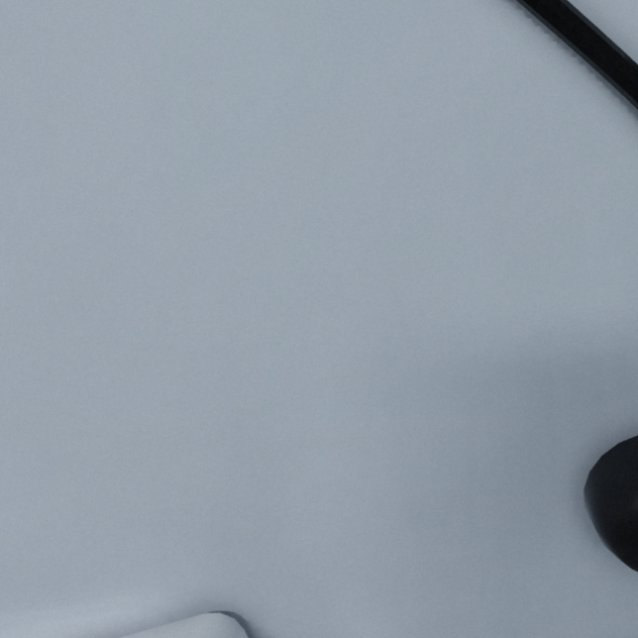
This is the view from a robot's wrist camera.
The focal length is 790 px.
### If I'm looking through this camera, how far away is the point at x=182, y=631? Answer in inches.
around 8.7 inches

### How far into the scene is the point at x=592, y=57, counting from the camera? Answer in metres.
around 0.170 metres

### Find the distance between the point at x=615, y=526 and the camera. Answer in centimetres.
around 19.1 centimetres

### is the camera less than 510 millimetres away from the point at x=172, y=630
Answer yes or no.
yes

